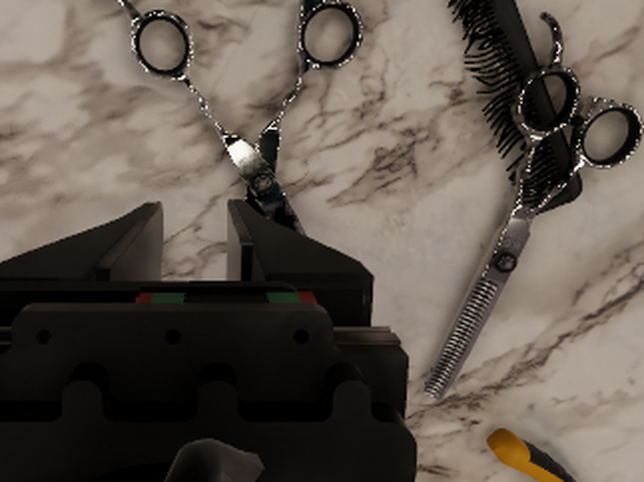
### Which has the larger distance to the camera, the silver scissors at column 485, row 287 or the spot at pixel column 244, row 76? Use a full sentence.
Between the silver scissors at column 485, row 287 and the spot at pixel column 244, row 76, the more distant from the lens is the silver scissors at column 485, row 287.

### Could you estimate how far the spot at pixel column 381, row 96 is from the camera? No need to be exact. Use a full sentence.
The spot at pixel column 381, row 96 sits 23 cm from the camera.

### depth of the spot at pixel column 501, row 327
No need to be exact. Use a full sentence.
In camera coordinates, the spot at pixel column 501, row 327 has a depth of 27 cm.

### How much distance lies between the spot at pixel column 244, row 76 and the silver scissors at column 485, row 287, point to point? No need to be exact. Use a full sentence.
Taking depth into account, the spot at pixel column 244, row 76 and the silver scissors at column 485, row 287 are 14 cm apart.

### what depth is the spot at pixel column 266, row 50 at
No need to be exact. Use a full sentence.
The spot at pixel column 266, row 50 is at a depth of 21 cm.

